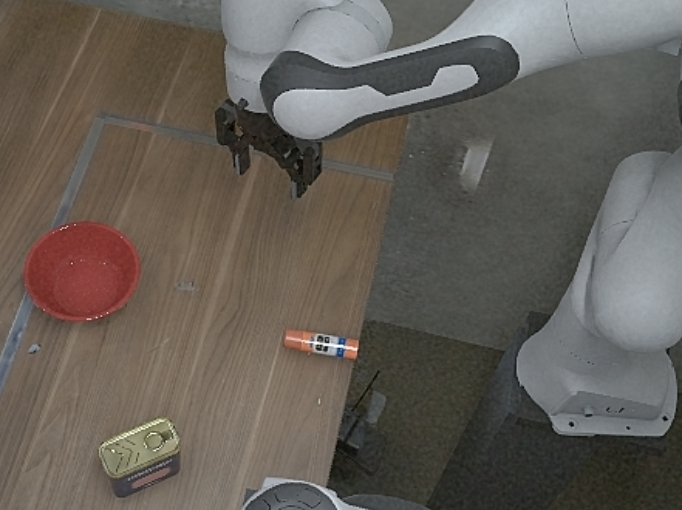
The distance from the red bowl seen at (73, 282) to the glue stick seen at (310, 342) is 0.36 m.
The distance from the spot at (19, 195) to the spot at (517, 193) is 0.93 m.
The distance from the spot at (549, 85) to the spot at (589, 155) is 0.19 m.
The distance from the spot at (668, 125) to the spot at (574, 288) is 0.59 m.
Along the camera's viewing axis, the glue stick seen at (310, 342) is 1.49 m out.
From the camera's viewpoint, the farther of the spot at (19, 195) and the spot at (166, 444) is the spot at (19, 195).
When the red bowl seen at (73, 282) and the spot at (517, 193) are compared by camera distance, the farther is the spot at (517, 193).
The distance from the camera to the spot at (549, 85) comes out to 1.76 m.
